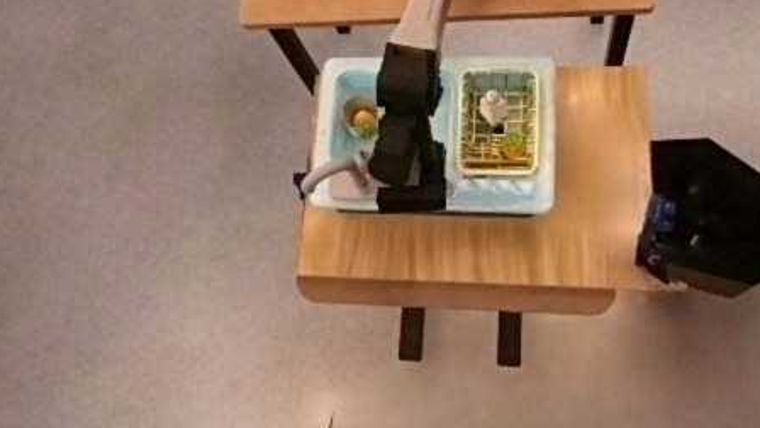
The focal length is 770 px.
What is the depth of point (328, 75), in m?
1.336
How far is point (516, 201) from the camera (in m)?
1.224
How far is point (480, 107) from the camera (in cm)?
130.1
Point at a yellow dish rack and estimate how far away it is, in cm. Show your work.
Pixel: (479, 167)
Edge pixels: (458, 122), (539, 122)
Size in the image = 539 − 458 = 81 px
Actual size ≈ 13.2 cm
Depth = focal length × actual size / size in the image = 770 × 13.2 / 81 = 125.5 cm
